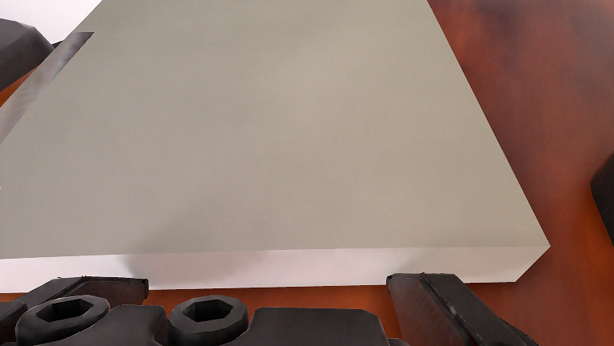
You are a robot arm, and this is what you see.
For this image, determine the depth of the surface at 204,183. Report lengths in m.
0.109
In this image, which is closer: the surface at 234,17 or the surface at 226,144?
surface at 226,144
How far away from the viewer does the surface at 276,51 sit, in m?
0.155
The surface at 221,54 or the surface at 81,195, farther from camera?
surface at 221,54
From the camera, how far is the surface at 356,88, in m?
0.139
